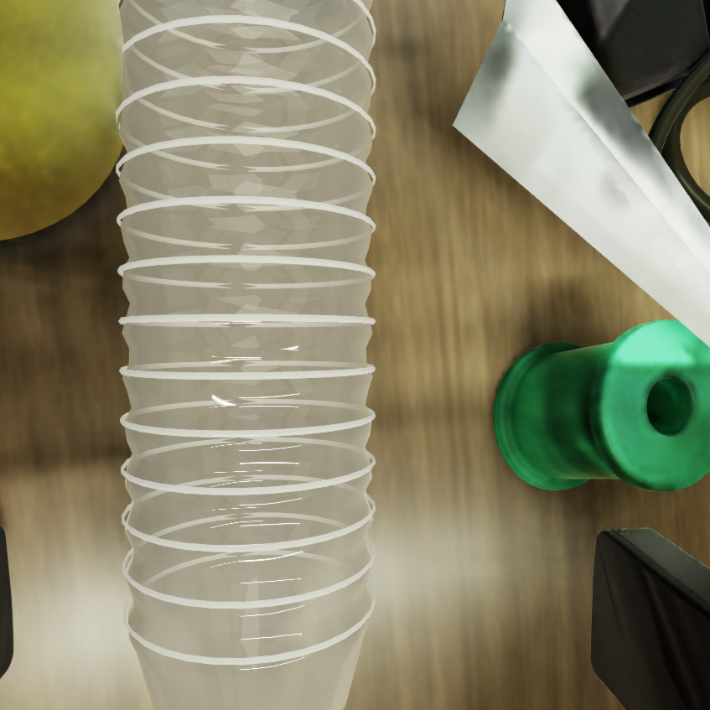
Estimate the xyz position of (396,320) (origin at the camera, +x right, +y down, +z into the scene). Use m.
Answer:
(0.013, -0.011, 0.188)

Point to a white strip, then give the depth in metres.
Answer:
[577,136], 0.151 metres

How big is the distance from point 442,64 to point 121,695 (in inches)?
8.41

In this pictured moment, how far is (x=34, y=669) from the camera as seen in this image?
159mm

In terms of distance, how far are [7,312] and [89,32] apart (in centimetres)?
9.2

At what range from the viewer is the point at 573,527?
21.1 centimetres

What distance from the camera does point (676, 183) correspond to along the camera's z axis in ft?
0.498

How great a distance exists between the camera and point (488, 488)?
0.200 m

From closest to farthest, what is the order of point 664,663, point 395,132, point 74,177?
point 664,663 → point 74,177 → point 395,132

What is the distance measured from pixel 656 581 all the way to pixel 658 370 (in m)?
0.119

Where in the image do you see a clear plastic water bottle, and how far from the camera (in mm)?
[215,201], 114 mm

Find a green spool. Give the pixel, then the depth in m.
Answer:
[652, 400], 0.187 m

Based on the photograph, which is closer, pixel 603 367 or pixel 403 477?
pixel 603 367

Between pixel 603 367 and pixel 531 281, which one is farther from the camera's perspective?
pixel 531 281

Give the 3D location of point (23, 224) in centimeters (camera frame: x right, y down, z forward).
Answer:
(-7.7, -3.0, 13.5)

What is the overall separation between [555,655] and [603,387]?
0.347 feet

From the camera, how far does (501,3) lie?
7.73 inches

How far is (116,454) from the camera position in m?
0.164

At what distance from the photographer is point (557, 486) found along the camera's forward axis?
0.669 ft

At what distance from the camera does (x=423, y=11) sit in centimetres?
18.8
